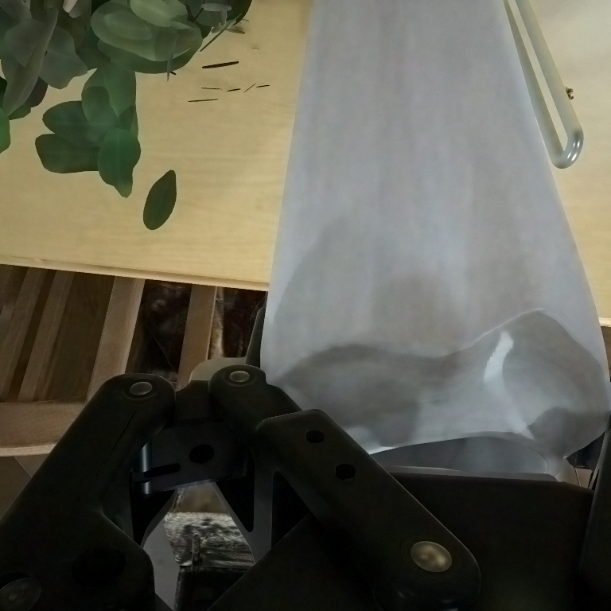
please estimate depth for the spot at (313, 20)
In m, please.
0.216 m.
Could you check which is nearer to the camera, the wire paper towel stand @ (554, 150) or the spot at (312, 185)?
The spot at (312, 185).
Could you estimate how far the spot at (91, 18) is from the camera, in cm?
24.4 cm.
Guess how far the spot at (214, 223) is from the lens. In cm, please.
55.8 cm.
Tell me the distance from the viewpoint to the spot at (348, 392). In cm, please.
10.9 cm.
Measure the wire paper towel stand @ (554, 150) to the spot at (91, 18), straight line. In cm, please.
19.5 cm.
